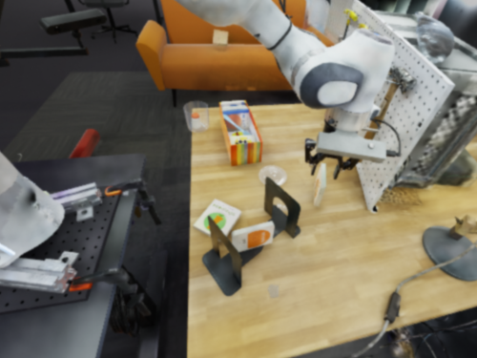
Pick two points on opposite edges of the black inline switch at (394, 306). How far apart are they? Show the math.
True span ≈ 6.4 cm
Edge pixels: (389, 323), (398, 294)
Apparent span = sqrt((398 - 389)^2 + (323 - 294)^2) = 30 px
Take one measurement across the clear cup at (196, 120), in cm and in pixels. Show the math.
True span ≈ 12.3 cm
Edge pixels: (196, 101), (196, 132)
Apparent span = 132 - 101 = 31 px
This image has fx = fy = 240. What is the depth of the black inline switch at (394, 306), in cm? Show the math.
Depth = focal length * true span / apparent span = 240 * 6.4 / 30 = 51.2 cm
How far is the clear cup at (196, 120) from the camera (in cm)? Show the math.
Depth = focal length * true span / apparent span = 240 * 12.3 / 31 = 95.2 cm
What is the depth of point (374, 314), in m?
0.523
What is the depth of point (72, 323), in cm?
46.8
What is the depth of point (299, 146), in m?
0.921
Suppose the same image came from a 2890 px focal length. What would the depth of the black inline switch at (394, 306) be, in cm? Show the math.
Depth = focal length * true span / apparent span = 2890 * 6.4 / 30 = 616.5 cm
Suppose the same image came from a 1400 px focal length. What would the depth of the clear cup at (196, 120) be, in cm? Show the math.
Depth = focal length * true span / apparent span = 1400 * 12.3 / 31 = 555.5 cm
